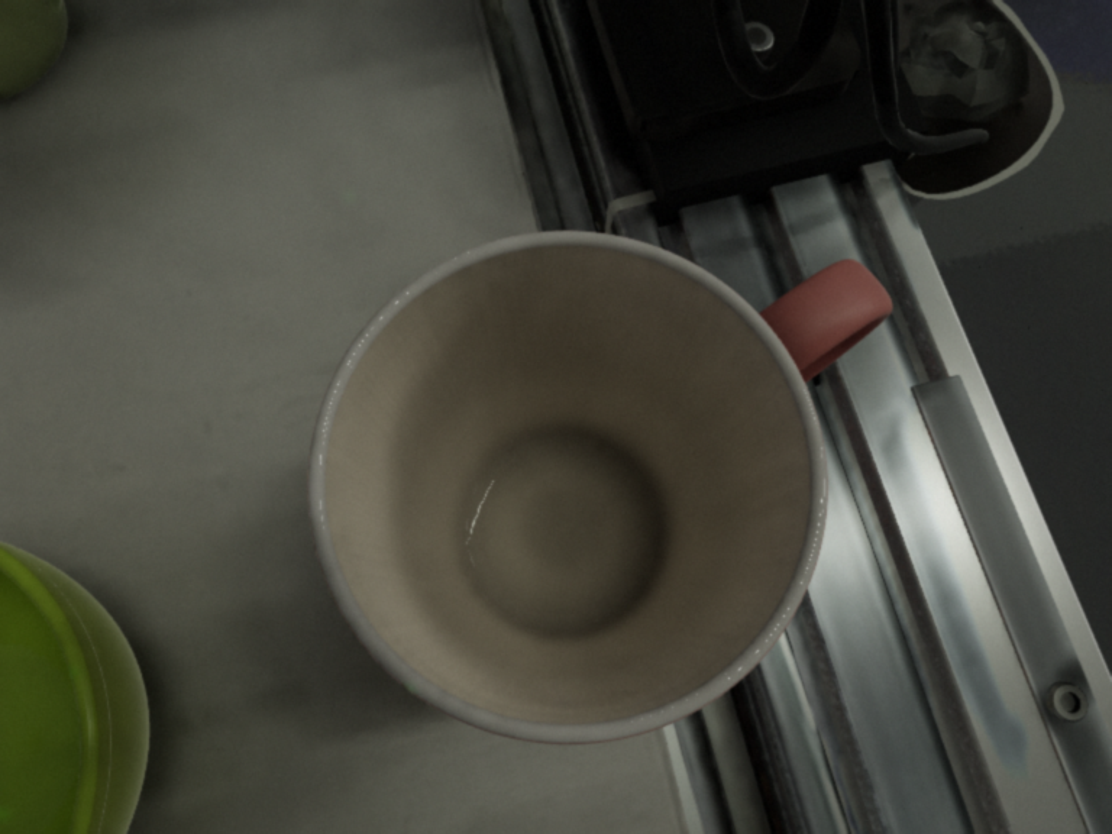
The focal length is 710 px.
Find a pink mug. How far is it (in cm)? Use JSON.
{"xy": [517, 419], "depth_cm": 20.0}
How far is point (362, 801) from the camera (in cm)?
19.2
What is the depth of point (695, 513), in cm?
18.3
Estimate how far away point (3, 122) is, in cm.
24.9
